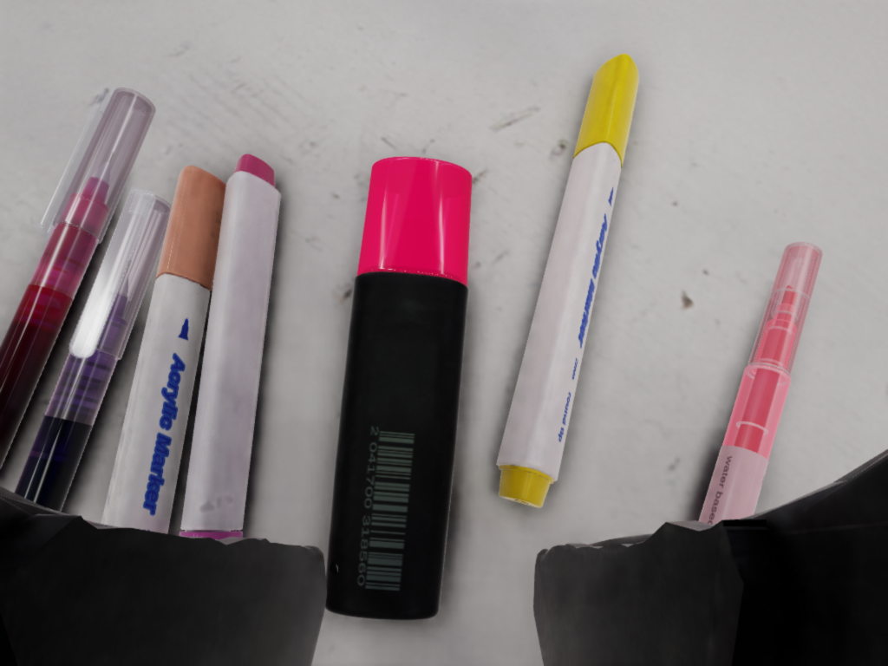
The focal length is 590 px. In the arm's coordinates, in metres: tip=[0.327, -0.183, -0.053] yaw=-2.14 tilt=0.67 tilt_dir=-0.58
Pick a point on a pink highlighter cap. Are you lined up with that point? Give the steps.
Pink highlighter cap: at (435, 240)
Where the gripper would land, going straight down: (431, 535)
Gap right in the picture: about 0.001 m
Gap up in the picture: about 0.066 m
Picture right, in the arm's axes = (cos(yaw), sin(yaw)) = (cos(-2.14), sin(-2.14)) = (-0.539, -0.842)
Picture up, in the arm's axes = (-sin(yaw), cos(yaw)) = (0.842, -0.539)
Move = gap right * picture right + gap up * picture up = 0.001 * (-0.539, -0.842) + 0.066 * (0.842, -0.539) = (0.055, -0.036) m
Target = tip + move = (0.327, -0.183) + (0.055, -0.036) = (0.382, -0.219) m
Length of the move = sqrt(0.055^2 + (-0.036)^2) = 0.066 m
Lined up (within 0.02 m)? 0.066 >= 0.02, so no
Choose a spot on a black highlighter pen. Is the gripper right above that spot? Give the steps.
Black highlighter pen: at (392, 336)
Where the gripper would land, going straight down: (431, 535)
Gap right in the picture: about -0.009 m
Gap up in the picture: about 0.042 m
Picture right, in the arm's axes = (cos(yaw), sin(yaw)) = (cos(-2.14), sin(-2.14)) = (-0.539, -0.842)
Picture up, in the arm's axes = (-sin(yaw), cos(yaw)) = (0.842, -0.539)
Move = gap right * picture right + gap up * picture up = -0.009 * (-0.539, -0.842) + 0.042 * (0.842, -0.539) = (0.040, -0.015) m
Target = tip + move = (0.327, -0.183) + (0.040, -0.015) = (0.367, -0.198) m
Length of the move = sqrt(0.040^2 + (-0.015)^2) = 0.043 m
Lined up (within 0.02 m)? 0.043 >= 0.02, so no
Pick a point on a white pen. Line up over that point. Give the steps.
White pen: at (244, 219)
Where the gripper would land, going straight down: (431, 535)
Gap right in the picture: about -0.046 m
Gap up in the picture: about 0.074 m
Picture right, in the arm's axes = (cos(yaw), sin(yaw)) = (cos(-2.14), sin(-2.14)) = (-0.539, -0.842)
Picture up, in the arm's axes = (-sin(yaw), cos(yaw)) = (0.842, -0.539)
Move = gap right * picture right + gap up * picture up = -0.046 * (-0.539, -0.842) + 0.074 * (0.842, -0.539) = (0.087, -0.001) m
Target = tip + move = (0.327, -0.183) + (0.087, -0.001) = (0.414, -0.184) m
Length of the move = sqrt(0.087^2 + (-0.001)^2) = 0.087 m
Lined up already (within 0.02 m)? 0.087 >= 0.02, so no
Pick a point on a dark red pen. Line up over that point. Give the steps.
Dark red pen: at (57, 266)
Where the gripper would land, going straight down: (431, 535)
Gap right in the picture: about -0.092 m
Gap up in the picture: about 0.062 m
Picture right, in the arm's axes = (cos(yaw), sin(yaw)) = (cos(-2.14), sin(-2.14)) = (-0.539, -0.842)
Picture up, in the arm's axes = (-sin(yaw), cos(yaw)) = (0.842, -0.539)
Move = gap right * picture right + gap up * picture up = -0.092 * (-0.539, -0.842) + 0.062 * (0.842, -0.539) = (0.102, 0.044) m
Target = tip + move = (0.327, -0.183) + (0.102, 0.044) = (0.429, -0.139) m
Length of the move = sqrt(0.102^2 + 0.044^2) = 0.111 m
Lined up already (within 0.02 m)? 0.111 >= 0.02, so no
